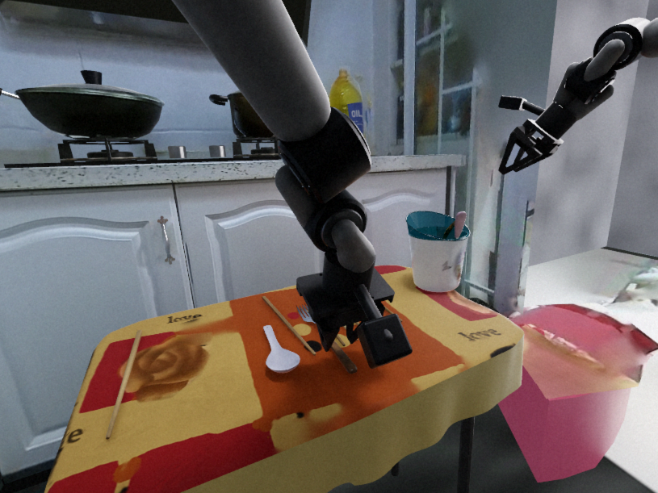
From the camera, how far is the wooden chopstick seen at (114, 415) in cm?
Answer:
Roughly 37.6 cm
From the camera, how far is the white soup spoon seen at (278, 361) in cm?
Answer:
Roughly 44.6 cm
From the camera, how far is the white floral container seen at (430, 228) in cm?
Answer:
Roughly 69.4 cm
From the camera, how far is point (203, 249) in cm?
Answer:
Roughly 89.0 cm
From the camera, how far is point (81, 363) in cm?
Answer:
Roughly 84.8 cm
